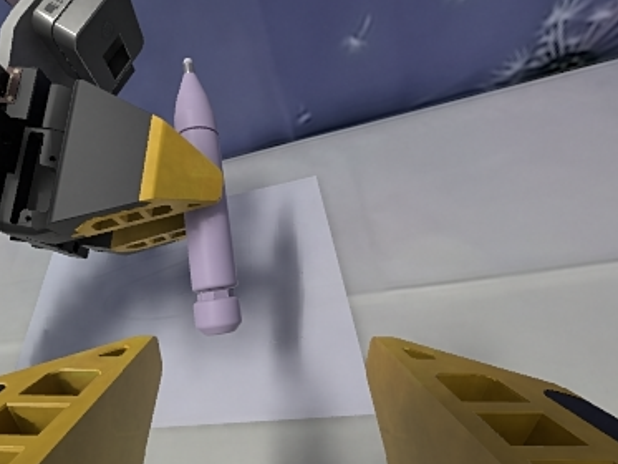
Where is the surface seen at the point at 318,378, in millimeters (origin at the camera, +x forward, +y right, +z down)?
(225, 2, 98)

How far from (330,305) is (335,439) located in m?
0.086

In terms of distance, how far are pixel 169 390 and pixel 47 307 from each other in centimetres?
16.7

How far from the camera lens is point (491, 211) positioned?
0.952ft

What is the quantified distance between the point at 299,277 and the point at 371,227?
7.3 cm

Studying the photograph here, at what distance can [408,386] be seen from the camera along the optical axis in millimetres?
74

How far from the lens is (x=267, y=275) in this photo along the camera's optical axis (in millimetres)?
276

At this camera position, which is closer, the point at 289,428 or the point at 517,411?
the point at 517,411

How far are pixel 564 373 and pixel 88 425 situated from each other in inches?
9.76

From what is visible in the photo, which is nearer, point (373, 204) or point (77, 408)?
point (77, 408)

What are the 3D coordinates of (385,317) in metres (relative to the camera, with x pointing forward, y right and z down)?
(0.249, 0.047, 0.061)

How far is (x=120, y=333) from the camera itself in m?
0.260

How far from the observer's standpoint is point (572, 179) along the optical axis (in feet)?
0.977

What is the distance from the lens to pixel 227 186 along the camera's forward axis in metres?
0.348

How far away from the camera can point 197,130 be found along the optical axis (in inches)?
6.27

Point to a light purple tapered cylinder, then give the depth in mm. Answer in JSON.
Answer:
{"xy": [209, 277], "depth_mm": 145}

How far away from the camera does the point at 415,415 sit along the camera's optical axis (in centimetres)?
7.1

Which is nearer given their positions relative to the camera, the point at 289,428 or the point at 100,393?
the point at 100,393
